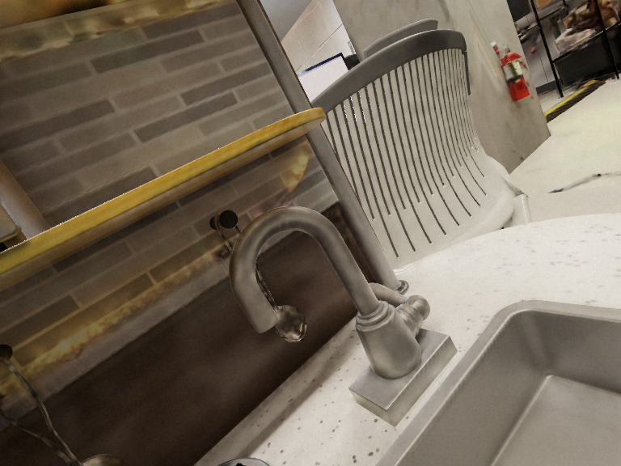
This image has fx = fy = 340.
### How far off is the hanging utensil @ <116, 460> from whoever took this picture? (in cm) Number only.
26.0

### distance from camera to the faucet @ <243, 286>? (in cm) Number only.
24.4

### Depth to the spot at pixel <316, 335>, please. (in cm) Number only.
41.8

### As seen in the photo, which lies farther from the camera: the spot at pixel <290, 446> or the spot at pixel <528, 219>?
spot at pixel <528, 219>

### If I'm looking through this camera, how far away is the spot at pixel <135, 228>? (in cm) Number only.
30.5

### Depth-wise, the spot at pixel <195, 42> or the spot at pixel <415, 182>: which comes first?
spot at pixel <195, 42>

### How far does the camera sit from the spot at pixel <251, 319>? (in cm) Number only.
25.1

